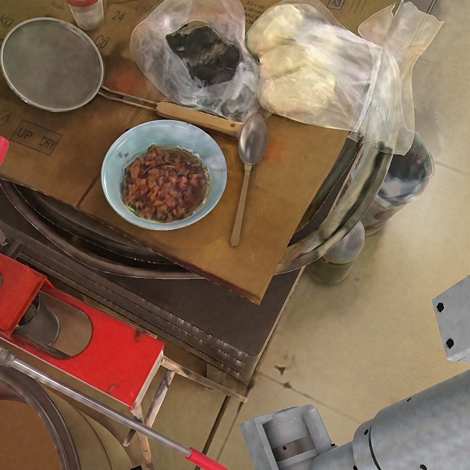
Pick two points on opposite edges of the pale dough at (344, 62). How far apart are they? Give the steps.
Real size ~ 23.9 cm
Endpoints: (259, 41), (411, 80)
Size in the image = sqrt((411 - 259)**2 + (80 - 41)**2) = 157 px
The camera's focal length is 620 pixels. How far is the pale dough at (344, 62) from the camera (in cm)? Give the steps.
Distance from the camera = focal length * real size / size in the image = 620 * 23.9 / 157 = 94.4 cm
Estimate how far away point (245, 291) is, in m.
0.847
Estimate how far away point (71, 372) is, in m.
0.718
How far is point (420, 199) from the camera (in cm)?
181.1
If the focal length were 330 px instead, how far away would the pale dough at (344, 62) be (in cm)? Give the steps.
Distance from the camera = focal length * real size / size in the image = 330 * 23.9 / 157 = 50.2 cm
